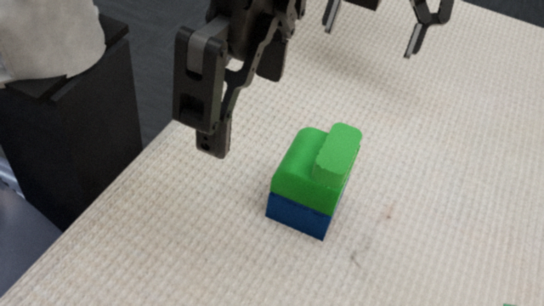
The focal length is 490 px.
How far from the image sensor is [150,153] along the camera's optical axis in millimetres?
533

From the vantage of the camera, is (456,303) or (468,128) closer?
(456,303)

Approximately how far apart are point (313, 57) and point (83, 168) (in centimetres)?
35.2

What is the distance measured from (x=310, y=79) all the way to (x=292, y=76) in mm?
24

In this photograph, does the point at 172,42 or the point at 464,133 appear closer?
the point at 464,133

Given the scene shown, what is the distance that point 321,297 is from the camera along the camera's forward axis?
1.460ft

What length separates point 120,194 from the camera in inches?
19.46

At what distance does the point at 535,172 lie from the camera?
57.7 cm

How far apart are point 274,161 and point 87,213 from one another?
0.200 metres

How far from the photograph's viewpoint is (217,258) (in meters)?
0.459

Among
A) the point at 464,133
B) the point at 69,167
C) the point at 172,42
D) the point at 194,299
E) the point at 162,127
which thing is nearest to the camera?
the point at 194,299

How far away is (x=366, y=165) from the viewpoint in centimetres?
55.6

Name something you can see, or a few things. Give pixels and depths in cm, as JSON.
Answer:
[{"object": "green block", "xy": [319, 179], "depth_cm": 42.5}, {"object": "blue block", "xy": [303, 220], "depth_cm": 47.3}]

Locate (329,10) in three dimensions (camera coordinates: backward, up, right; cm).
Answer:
(-55.1, 15.9, 6.4)

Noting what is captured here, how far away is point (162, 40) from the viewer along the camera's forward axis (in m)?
1.818

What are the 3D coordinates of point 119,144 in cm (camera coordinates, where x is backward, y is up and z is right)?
(-74.7, 1.2, -23.1)

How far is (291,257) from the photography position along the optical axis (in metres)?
0.468

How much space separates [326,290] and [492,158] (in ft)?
0.911
